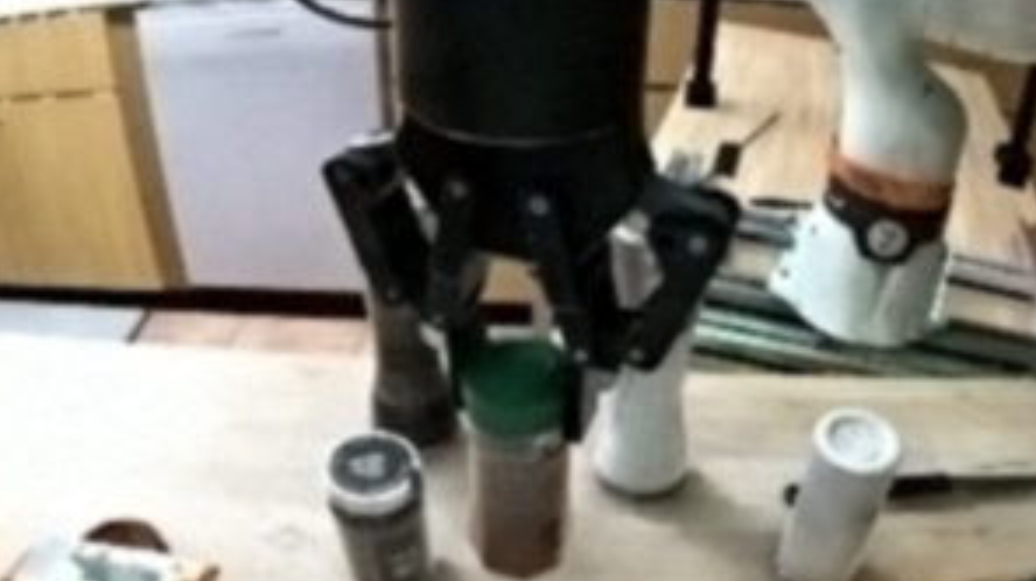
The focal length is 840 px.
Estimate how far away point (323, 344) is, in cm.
213.0
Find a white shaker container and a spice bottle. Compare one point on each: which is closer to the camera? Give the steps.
White shaker container: at (827, 547), depth ≈ 44.4 cm
Spice bottle: at (519, 481), depth ≈ 30.8 cm
Depths: 30.8 < 44.4
Closer to the camera: spice bottle
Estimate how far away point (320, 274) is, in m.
2.10
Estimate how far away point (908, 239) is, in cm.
69.6
